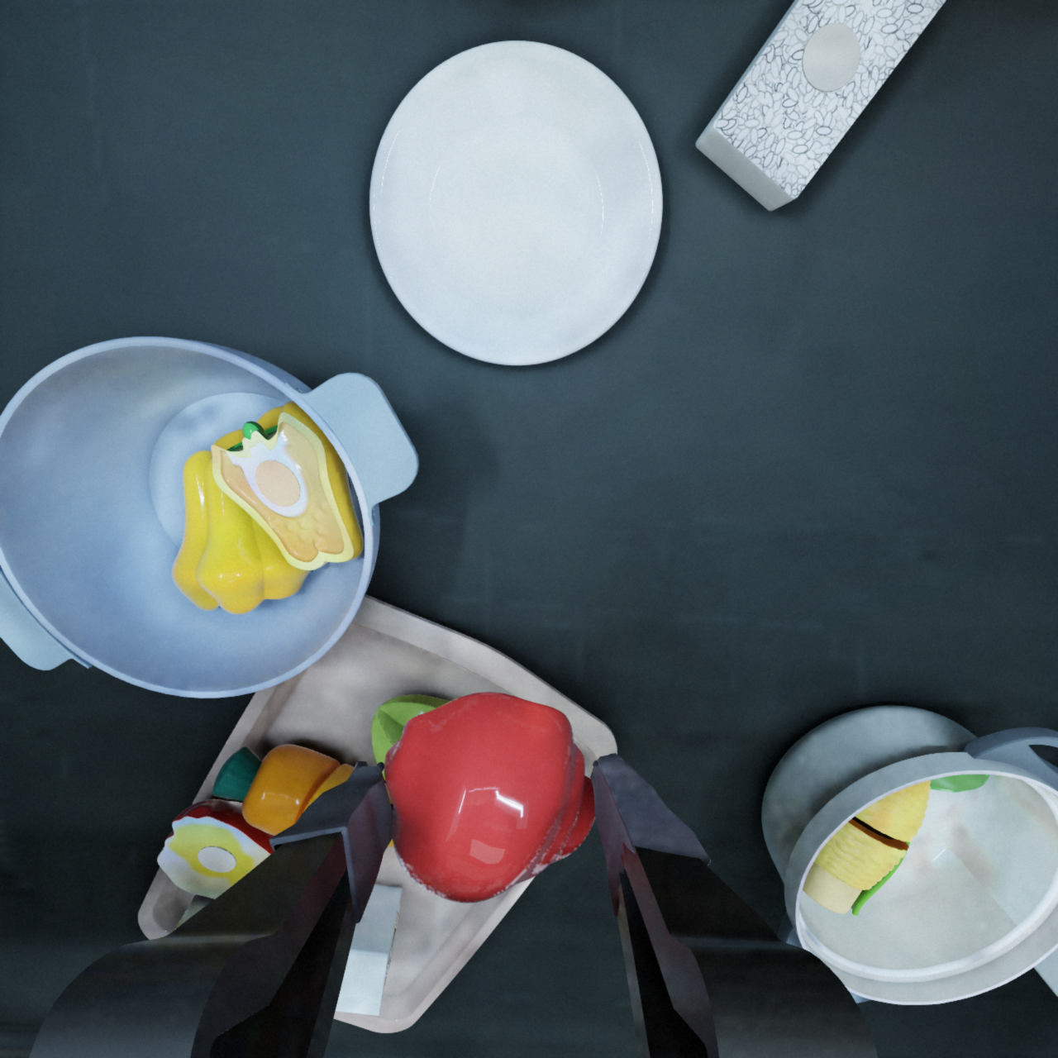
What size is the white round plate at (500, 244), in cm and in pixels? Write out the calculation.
Actual span ~ 9.9 cm
Opposite edges: (369, 202), (662, 202)
Span in the image = 662 - 369 = 293 px
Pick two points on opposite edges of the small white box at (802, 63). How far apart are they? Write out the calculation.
Actual span ~ 3.7 cm
Opposite edges: (768, 38), (863, 109)
Span in the image = sqrt((863 - 768)**2 + (109 - 38)**2) = 119 px
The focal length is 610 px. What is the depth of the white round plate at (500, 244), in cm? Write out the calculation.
Depth = focal length * actual span / span in the image = 610 * 9.9 / 293 = 20.6 cm
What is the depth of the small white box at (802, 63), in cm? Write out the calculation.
Depth = focal length * actual span / span in the image = 610 * 3.7 / 119 = 19.0 cm
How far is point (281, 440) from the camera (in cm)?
20.1
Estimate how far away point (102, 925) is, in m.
0.31
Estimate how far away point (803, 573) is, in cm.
26.2
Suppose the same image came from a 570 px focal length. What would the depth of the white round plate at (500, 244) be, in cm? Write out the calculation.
Depth = focal length * actual span / span in the image = 570 * 9.9 / 293 = 19.3 cm
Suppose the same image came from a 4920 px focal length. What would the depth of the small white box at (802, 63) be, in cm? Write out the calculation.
Depth = focal length * actual span / span in the image = 4920 * 3.7 / 119 = 153.0 cm
